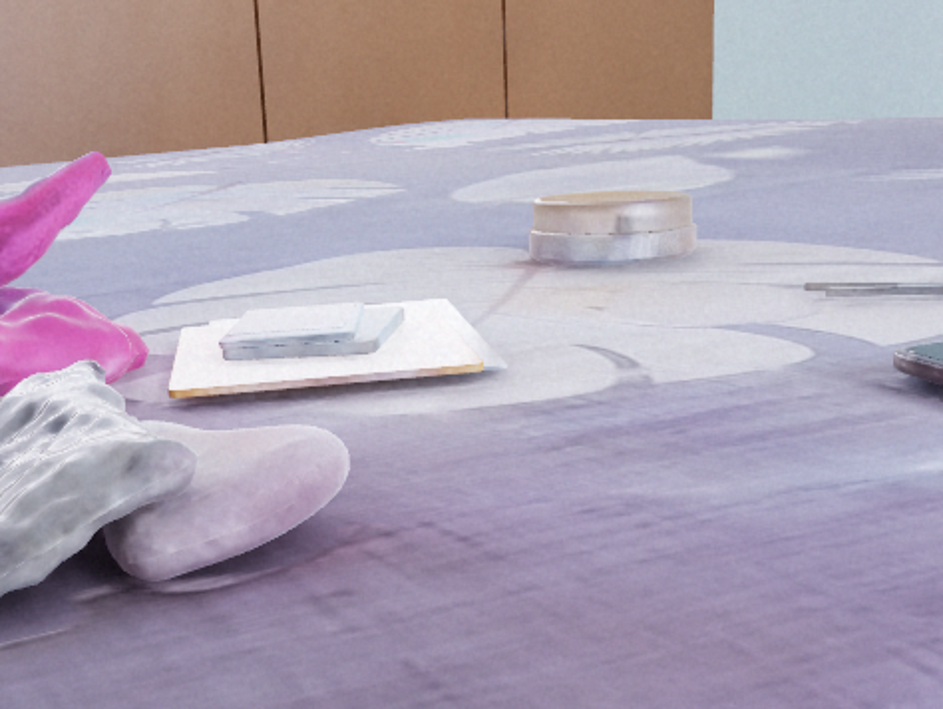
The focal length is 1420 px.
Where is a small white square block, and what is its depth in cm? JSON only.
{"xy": [341, 355], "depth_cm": 43.4}
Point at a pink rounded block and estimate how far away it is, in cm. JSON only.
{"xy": [255, 471], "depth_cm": 26.1}
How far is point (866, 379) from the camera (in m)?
0.383
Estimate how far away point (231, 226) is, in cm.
90.7
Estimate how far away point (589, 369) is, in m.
0.423
